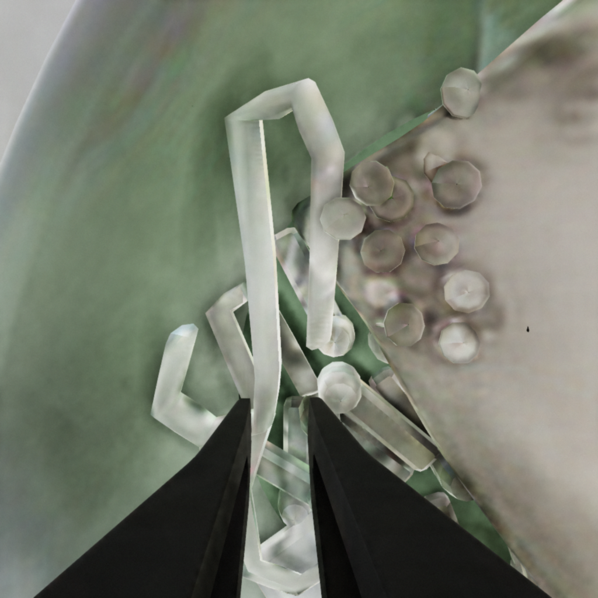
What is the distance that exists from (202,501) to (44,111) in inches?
2.67

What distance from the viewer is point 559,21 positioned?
0.265 ft

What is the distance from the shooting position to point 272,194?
0.14 metres

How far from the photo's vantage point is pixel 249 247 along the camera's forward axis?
0.334 feet

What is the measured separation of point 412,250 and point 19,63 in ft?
0.51

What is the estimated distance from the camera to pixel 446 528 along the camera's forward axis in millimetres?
55

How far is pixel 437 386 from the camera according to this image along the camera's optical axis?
0.11 m

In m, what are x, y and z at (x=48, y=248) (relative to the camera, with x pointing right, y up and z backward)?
(-0.049, 0.010, -0.079)

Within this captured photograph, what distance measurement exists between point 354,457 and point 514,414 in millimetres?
50

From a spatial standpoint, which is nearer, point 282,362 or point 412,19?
point 412,19

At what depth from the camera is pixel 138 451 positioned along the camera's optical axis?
4.90 inches

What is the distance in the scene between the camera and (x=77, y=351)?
0.322 feet

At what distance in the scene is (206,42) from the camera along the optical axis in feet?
0.26

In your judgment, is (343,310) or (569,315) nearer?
(569,315)

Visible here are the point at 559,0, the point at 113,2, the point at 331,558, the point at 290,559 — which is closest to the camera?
the point at 113,2

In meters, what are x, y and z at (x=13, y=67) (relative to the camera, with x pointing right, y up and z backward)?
(-0.104, 0.084, -0.149)

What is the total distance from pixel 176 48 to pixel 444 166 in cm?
5.8

